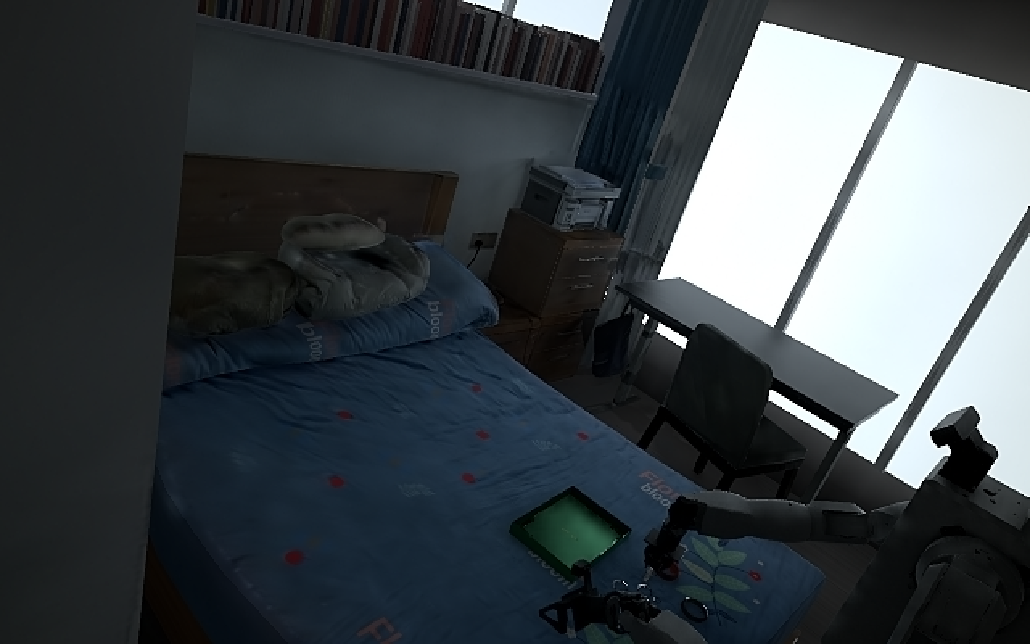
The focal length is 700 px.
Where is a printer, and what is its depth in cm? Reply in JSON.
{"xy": [570, 187], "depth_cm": 336.7}
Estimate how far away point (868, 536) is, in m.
1.76
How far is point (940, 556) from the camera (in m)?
1.20
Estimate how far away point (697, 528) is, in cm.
179.7
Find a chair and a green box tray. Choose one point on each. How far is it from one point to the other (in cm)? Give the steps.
Chair: pixel (729, 432), depth: about 276.5 cm
Green box tray: pixel (562, 520), depth: about 200.8 cm
Difference across the image: about 72.4 cm
Depth difference = 276.5 - 200.8 = 75.7 cm
Total distance = sqrt(difference across the image^2 + depth difference^2) = sqrt(72.4^2 + 75.7^2) = 104.7 cm
